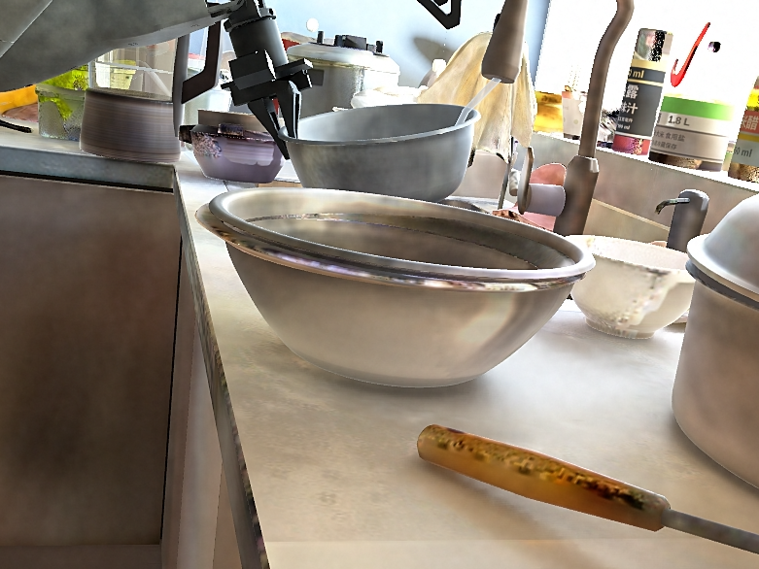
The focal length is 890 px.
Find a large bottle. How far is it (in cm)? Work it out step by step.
Pixel: (708, 64)
Edges: (668, 74), (739, 91)
Span in the image = √((739 − 668)² + (91 − 74)²) = 73 px
Real span ≈ 9.7 cm
Depth = focal length × real span ÷ span in the image = 890 × 9.7 ÷ 73 = 118.3 cm
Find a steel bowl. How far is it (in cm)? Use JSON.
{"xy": [348, 291], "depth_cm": 49.9}
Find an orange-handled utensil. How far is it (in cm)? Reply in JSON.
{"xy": [453, 450], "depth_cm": 45.0}
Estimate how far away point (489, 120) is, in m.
1.390
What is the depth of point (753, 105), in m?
1.129
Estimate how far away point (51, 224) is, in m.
1.418
